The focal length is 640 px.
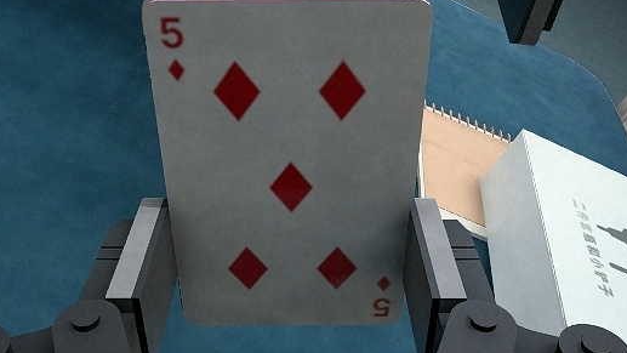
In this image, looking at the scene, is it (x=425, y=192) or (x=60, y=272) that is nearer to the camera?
(x=60, y=272)

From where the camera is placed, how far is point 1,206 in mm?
311

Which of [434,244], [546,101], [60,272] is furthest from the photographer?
[546,101]

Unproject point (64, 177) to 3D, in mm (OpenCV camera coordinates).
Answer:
(-133, 1, 341)

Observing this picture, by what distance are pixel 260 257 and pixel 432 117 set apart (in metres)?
0.425

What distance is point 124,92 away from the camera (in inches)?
16.34

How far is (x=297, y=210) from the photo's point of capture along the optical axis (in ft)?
0.493

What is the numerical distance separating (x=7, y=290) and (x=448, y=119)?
39.7cm

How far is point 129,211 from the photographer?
1.124 feet

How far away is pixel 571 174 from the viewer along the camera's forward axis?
45.5 centimetres

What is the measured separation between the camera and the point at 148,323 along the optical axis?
131 millimetres

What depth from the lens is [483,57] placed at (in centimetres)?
73.4

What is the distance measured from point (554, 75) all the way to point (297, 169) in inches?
28.41

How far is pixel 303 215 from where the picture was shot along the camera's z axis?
5.94 inches

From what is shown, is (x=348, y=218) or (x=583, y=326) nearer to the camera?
(x=583, y=326)

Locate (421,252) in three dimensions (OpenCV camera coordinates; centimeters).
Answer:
(2.3, 1.6, 13.6)

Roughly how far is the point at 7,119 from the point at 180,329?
15.8cm

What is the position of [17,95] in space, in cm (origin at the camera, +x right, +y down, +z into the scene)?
(-17.3, -4.7, 37.2)

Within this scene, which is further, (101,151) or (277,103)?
(101,151)

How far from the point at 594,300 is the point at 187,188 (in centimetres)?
28.7

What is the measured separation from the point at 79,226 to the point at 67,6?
0.693 feet

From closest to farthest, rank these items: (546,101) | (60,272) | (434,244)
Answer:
(434,244)
(60,272)
(546,101)

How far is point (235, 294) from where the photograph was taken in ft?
0.538
